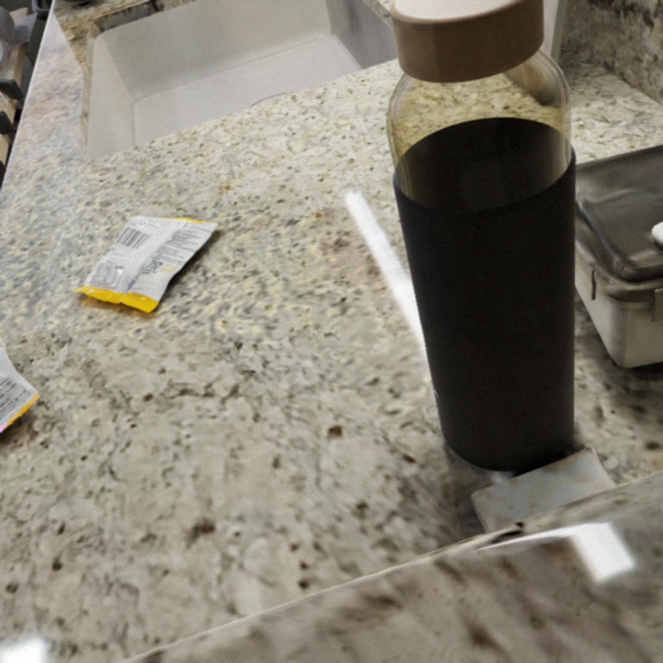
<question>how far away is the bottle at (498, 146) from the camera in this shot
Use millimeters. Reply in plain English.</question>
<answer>The bottle at (498, 146) sits about 232 millimetres away.</answer>
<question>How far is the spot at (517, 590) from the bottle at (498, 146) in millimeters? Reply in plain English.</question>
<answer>I get 140 millimetres.</answer>
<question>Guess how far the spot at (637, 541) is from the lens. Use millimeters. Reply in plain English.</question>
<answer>The spot at (637, 541) sits about 196 millimetres away.</answer>
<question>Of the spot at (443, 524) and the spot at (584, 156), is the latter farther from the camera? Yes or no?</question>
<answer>Yes</answer>
